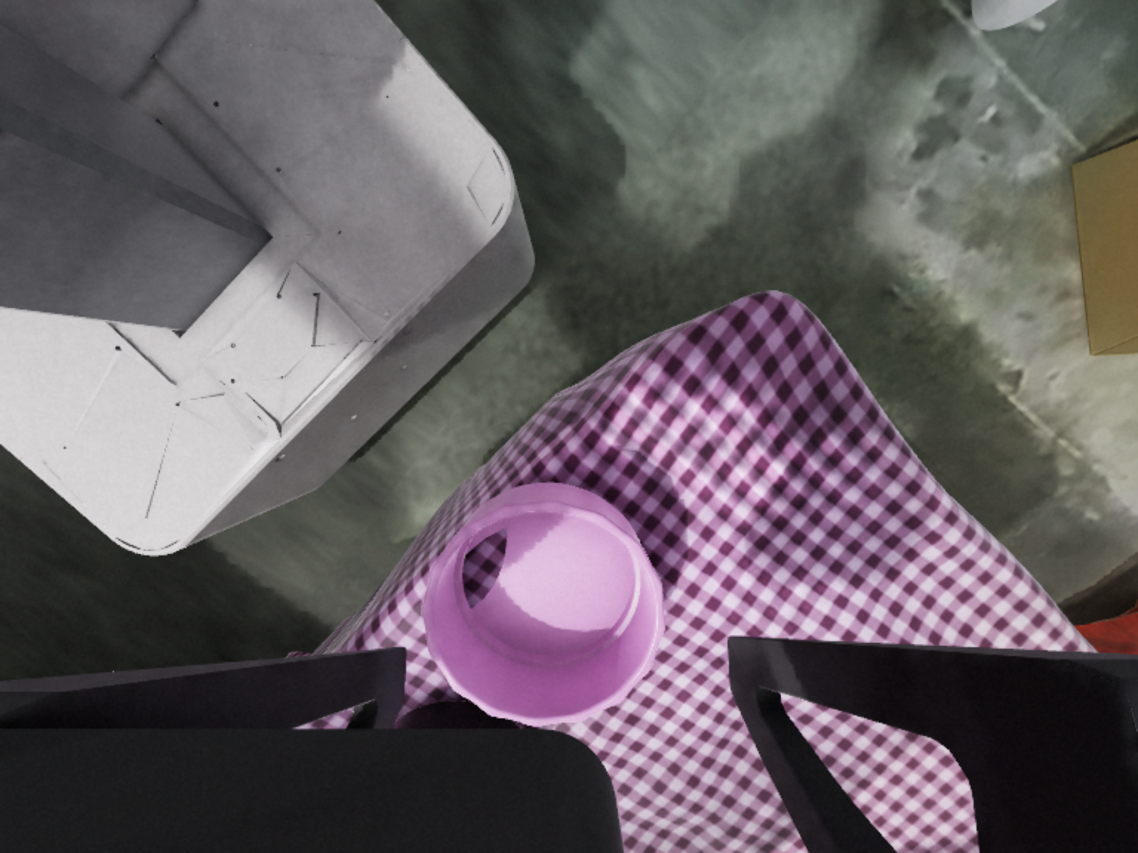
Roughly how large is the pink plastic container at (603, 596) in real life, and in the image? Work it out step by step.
Real size ≈ 7.0 cm
Edges: (484, 503), (596, 712)
Apparent size = √((596 - 484)² + (712 - 503)²) = 237 px
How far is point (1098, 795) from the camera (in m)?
0.032
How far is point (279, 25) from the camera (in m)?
0.280
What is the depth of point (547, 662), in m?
0.124
